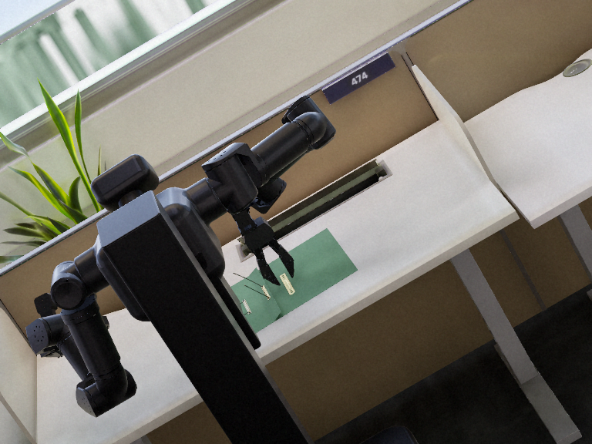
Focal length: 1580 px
pixel (486, 119) depth from viewpoint: 4.63 m
pixel (449, 303) depth from viewpoint: 4.93 m
pixel (135, 289) depth from viewpoint: 3.48 m
